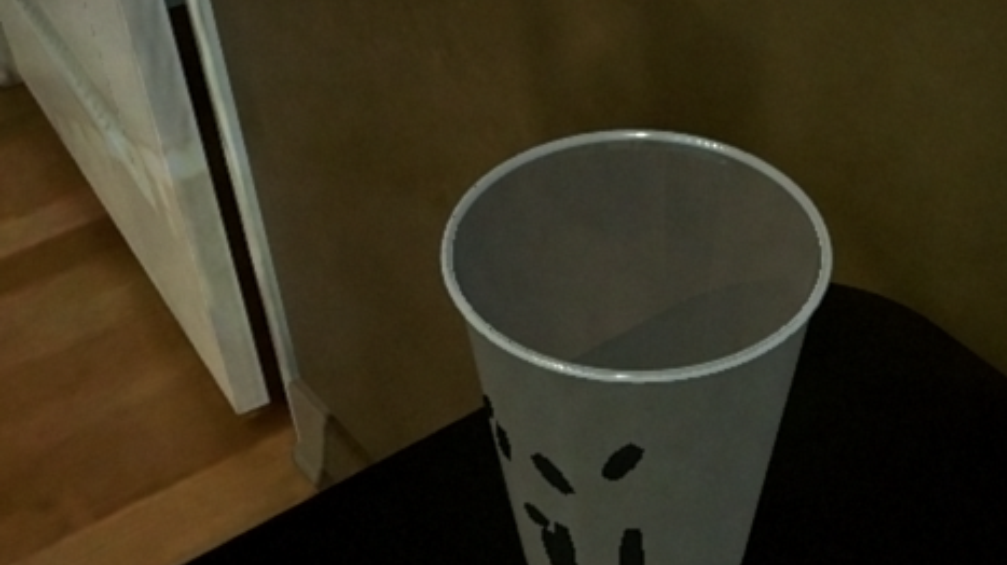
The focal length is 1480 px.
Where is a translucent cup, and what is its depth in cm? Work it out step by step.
Position in the image: (686, 264)
Edges: (476, 369), (769, 455)
Size in pixels = sqrt((769 - 476)^2 + (455 - 369)^2) = 305 px
True size: about 8.2 cm
Distance from the camera = focal length * true size / size in pixels = 1480 * 8.2 / 305 = 39.8 cm
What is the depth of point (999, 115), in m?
0.532
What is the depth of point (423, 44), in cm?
88.0
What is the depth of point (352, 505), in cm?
54.1
